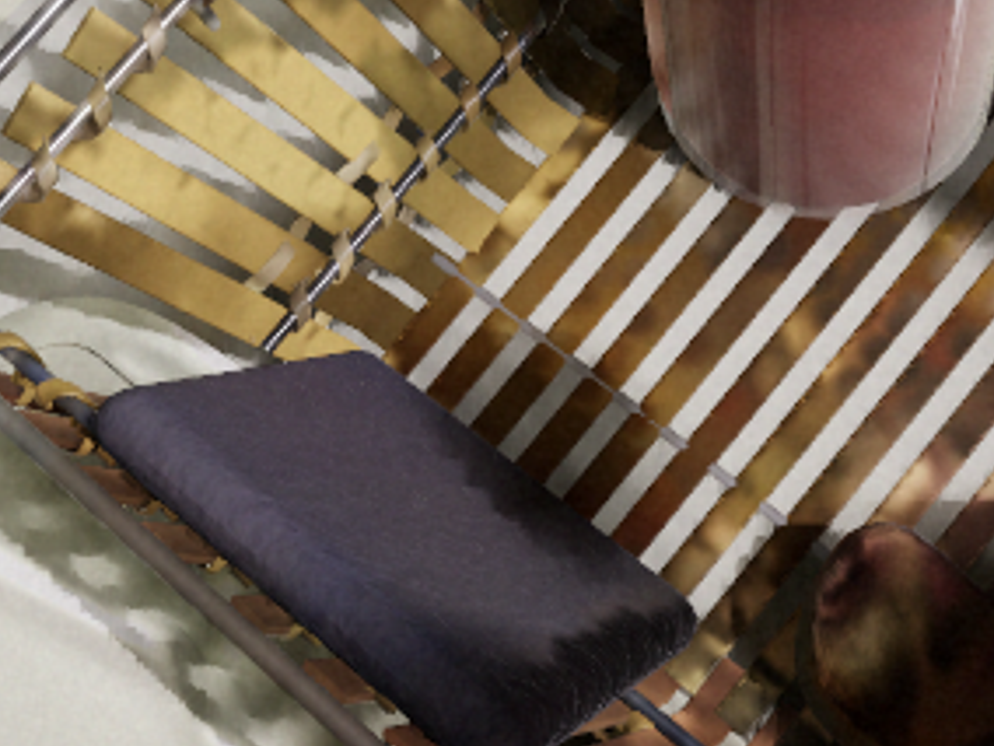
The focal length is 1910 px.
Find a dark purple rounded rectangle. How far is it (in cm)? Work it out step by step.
Pixel: (264, 474)
Endpoints: (192, 375), (606, 707)
Size in pixels = sqrt((606 - 192)^2 + (707 - 375)^2) = 531 px
Real size ≈ 8.6 cm
Distance from the camera = focal length * real size / size in pixels = 1910 * 8.6 / 531 = 30.9 cm
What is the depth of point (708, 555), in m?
0.36
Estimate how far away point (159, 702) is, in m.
0.37
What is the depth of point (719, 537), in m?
0.36
